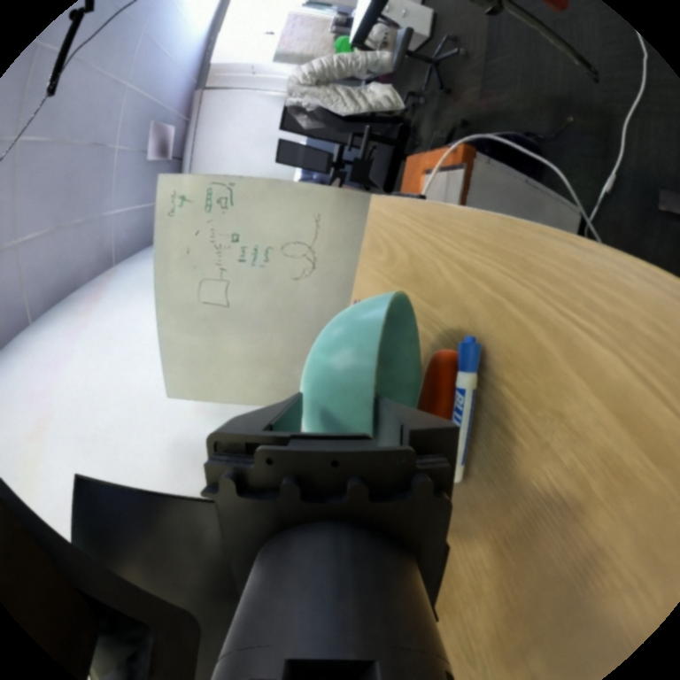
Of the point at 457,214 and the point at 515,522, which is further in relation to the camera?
the point at 457,214

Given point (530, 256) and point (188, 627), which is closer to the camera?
point (188, 627)

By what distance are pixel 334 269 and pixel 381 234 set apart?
330 mm

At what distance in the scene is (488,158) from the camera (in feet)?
1.932

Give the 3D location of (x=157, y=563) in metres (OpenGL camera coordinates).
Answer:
(-0.279, -0.342, -0.298)

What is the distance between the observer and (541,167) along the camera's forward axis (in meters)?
0.864

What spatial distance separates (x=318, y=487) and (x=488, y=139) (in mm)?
1219

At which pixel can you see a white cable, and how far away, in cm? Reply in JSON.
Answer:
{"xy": [608, 189], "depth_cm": 57.4}

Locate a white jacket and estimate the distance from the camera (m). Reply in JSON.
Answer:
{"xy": [309, 76], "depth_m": 0.980}

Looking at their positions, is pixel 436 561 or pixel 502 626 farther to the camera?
pixel 502 626

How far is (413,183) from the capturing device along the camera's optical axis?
84.6cm

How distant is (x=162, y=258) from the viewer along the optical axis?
683 mm

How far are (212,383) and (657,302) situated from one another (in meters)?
0.989

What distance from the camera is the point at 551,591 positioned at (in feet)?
0.327

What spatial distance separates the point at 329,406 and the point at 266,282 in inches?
25.97

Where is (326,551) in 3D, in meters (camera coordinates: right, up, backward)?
(-0.004, -0.055, -0.064)

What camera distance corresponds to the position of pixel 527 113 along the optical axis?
34.06 inches

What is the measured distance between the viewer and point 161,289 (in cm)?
71.9

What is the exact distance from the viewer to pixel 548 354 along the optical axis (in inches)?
5.94
